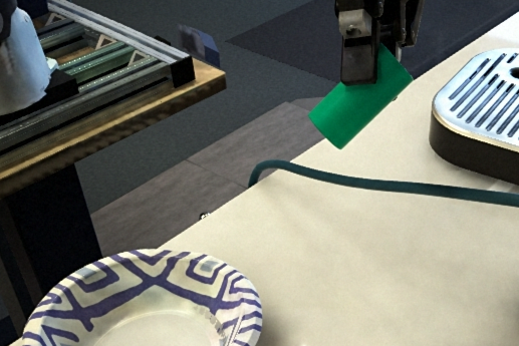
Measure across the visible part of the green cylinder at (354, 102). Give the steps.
Actual span ≈ 6.1 cm
Edge pixels: (322, 134), (397, 61)
Span in pixels = √((397 - 322)² + (134 - 61)²) = 105 px
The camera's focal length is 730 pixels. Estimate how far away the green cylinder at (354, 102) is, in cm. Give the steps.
Depth = focal length × actual span / span in pixels = 730 × 6.1 / 105 = 42.4 cm
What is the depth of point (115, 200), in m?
2.10
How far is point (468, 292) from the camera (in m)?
0.57
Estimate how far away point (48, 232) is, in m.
1.03
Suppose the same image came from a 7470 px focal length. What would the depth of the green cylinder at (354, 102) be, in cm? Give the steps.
Depth = focal length × actual span / span in pixels = 7470 × 6.1 / 105 = 434.0 cm
